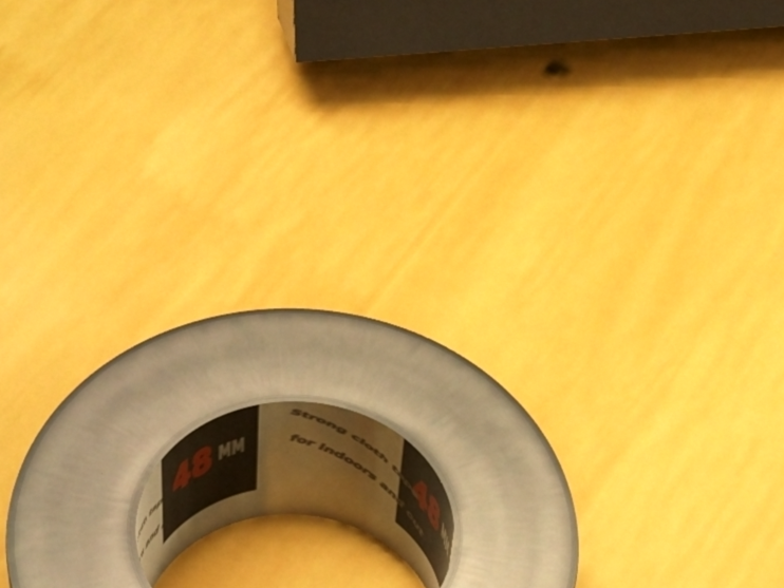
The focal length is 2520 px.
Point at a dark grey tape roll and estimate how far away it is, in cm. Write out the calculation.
Location: (249, 429)
Opposite edges: (6, 559), (578, 559)
Apparent size = 578 - 6 = 572 px
Real size: about 12.5 cm
Distance = focal length * real size / apparent size = 2520 * 12.5 / 572 = 55.1 cm
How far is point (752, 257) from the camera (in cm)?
68.0
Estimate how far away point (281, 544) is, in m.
0.61
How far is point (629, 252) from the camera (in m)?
0.68
